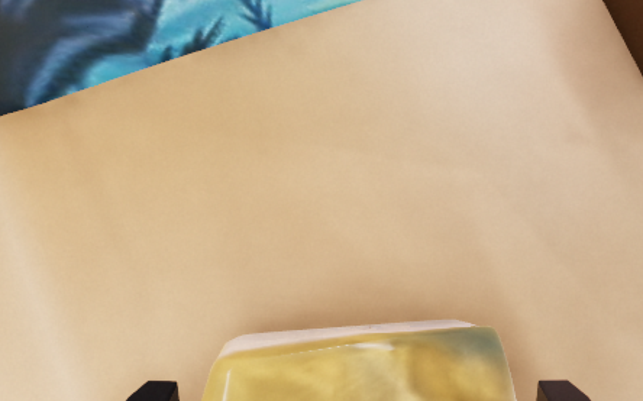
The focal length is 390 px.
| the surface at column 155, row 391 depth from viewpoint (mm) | 98 |
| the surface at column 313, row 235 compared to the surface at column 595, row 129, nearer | surface at column 313, row 235 |
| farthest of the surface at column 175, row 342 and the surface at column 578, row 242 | surface at column 578, row 242 |
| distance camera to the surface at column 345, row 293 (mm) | 146 |
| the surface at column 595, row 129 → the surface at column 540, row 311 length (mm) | 96 |
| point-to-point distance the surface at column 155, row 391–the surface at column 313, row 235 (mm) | 67 |
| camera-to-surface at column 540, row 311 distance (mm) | 158 |
